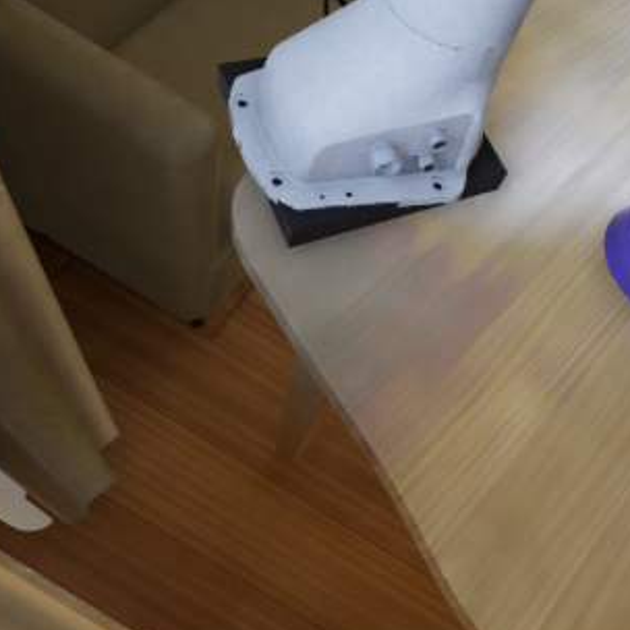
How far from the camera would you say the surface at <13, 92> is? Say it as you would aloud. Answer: Eighty-four centimetres.
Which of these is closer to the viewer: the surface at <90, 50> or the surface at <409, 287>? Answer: The surface at <409, 287>.
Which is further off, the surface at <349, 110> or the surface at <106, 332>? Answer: The surface at <106, 332>.
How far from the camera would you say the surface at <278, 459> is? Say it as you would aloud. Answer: One hundred twenty-four centimetres.
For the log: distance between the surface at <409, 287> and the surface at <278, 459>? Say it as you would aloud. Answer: Seventy-four centimetres.
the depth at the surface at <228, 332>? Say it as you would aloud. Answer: One hundred thirty-two centimetres.
